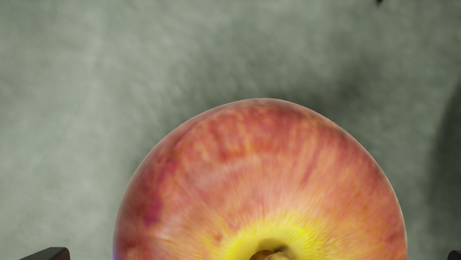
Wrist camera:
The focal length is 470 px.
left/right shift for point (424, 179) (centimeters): right 5.9
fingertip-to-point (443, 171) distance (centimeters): 8.4
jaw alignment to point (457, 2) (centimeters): right 7.3, up 6.5
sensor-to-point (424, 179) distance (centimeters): 15.8
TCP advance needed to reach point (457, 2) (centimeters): 6.9
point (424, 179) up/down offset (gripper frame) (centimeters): up 0.6
